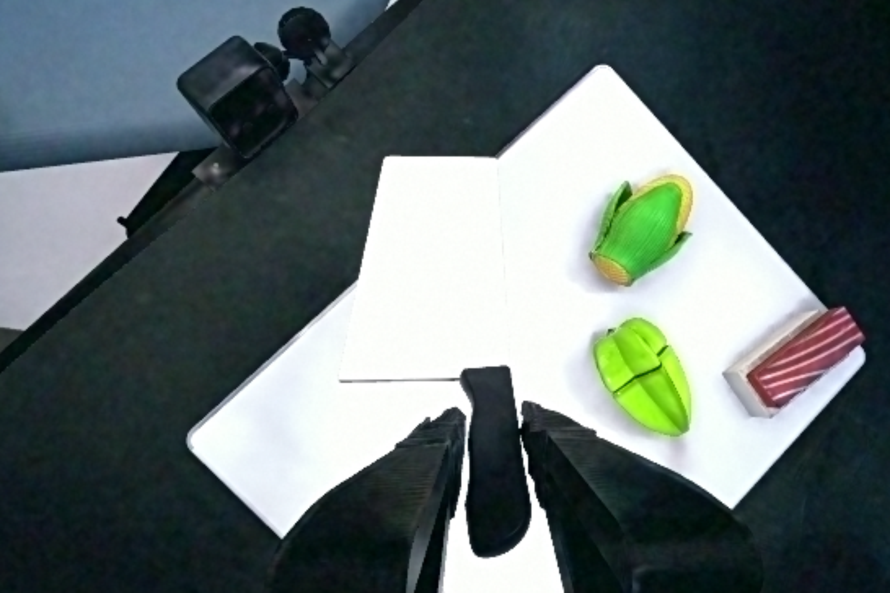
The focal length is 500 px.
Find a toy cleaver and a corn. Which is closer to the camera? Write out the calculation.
Toy cleaver: pixel (436, 202), depth ≈ 19.0 cm
Corn: pixel (654, 230), depth ≈ 29.0 cm
Compare the depths: 19.0 < 29.0
Closer: toy cleaver
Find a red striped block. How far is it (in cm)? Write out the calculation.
Position in the image: (809, 360)
Opposite edges: (758, 395), (853, 320)
Apparent size = sqrt((853 - 758)^2 + (395 - 320)^2) = 121 px
True size ≈ 7.7 cm
Depth = focal length * true size / apparent size = 500 * 7.7 / 121 = 31.8 cm
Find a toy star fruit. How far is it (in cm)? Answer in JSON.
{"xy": [656, 398], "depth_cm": 29.5}
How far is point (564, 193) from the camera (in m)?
0.327
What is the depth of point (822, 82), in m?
0.363
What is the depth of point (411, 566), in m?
0.072
